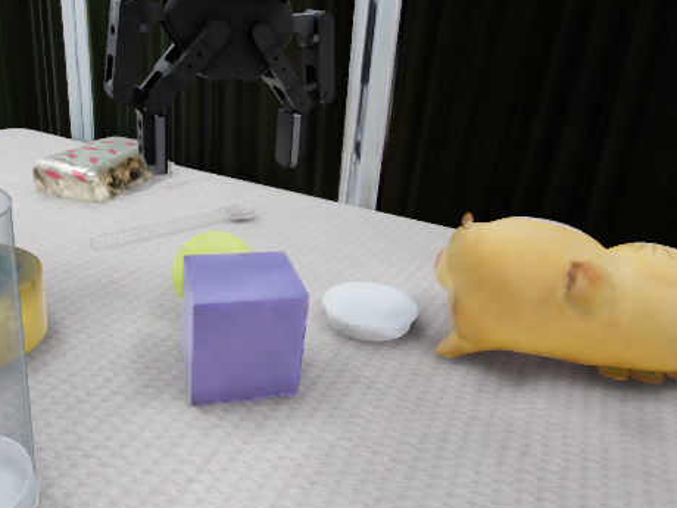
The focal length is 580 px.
The actual distance between the orange plush toy seen at (554,287) and the surface at (212,61) is close to 26 centimeters.
Checking the wrapped package seen at (66,174) against the purple cube seen at (227,351), the one with less depth is the purple cube.
The depth of the orange plush toy seen at (554,287) is 38 centimeters.
distance from the wrapped package seen at (66,174) to the purple cube seen at (227,351) is roughly 40 centimeters
Measured from the camera, the farther of the white round lid seen at (378,302) and the surface at (130,3) is the white round lid seen at (378,302).
